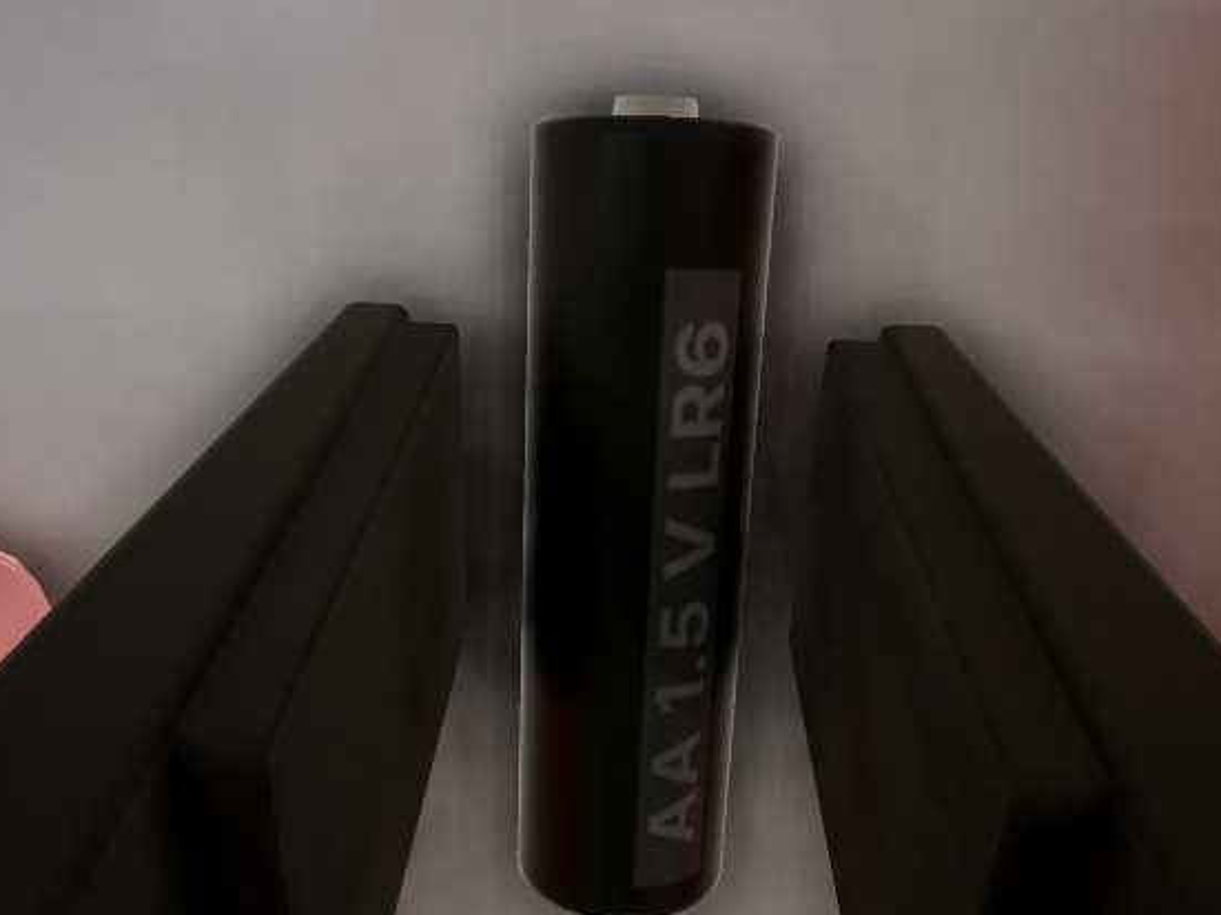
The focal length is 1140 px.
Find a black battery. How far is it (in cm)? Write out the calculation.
Position in the image: (606, 630)
Edges: (525, 502), (748, 514)
Span in pixels = √((748 - 525)² + (514 - 502)²) = 223 px
Physical span ≈ 1.3 cm
Distance = focal length · physical span / span in pixels = 1140 · 1.3 / 223 = 6.6 cm
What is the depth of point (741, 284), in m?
0.063
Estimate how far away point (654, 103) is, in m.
0.063
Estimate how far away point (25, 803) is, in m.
0.031
